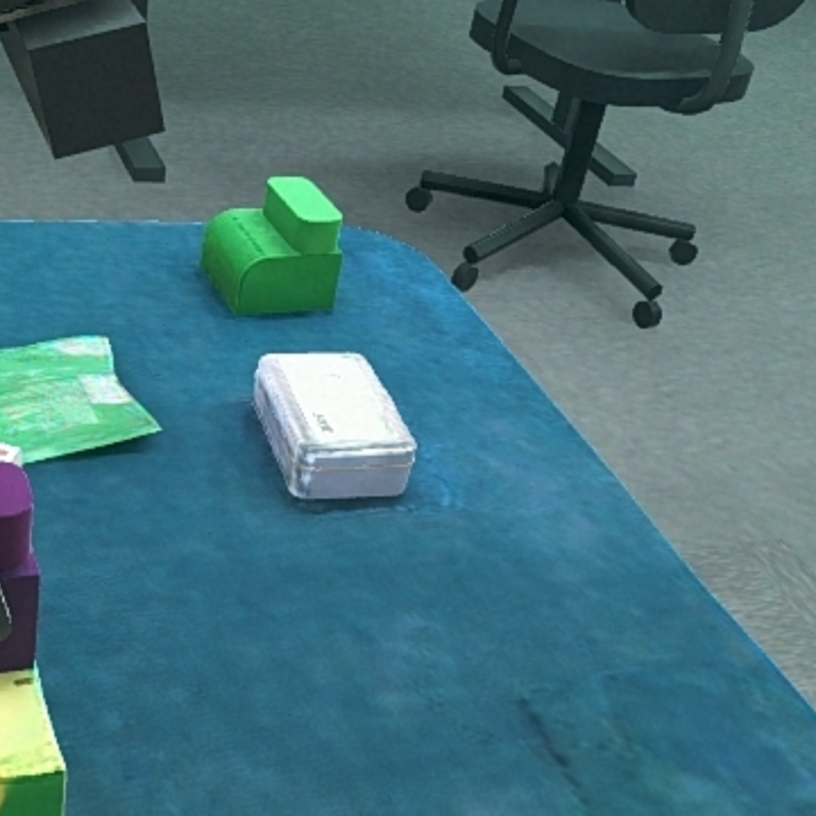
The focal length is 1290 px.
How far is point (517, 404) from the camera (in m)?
0.721
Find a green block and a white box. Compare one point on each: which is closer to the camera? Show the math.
Green block: pixel (300, 261), depth ≈ 75.4 cm
White box: pixel (359, 445), depth ≈ 61.1 cm
Comparison: 61.1 < 75.4
Answer: white box
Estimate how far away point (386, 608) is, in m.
0.561
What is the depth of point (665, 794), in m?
0.494
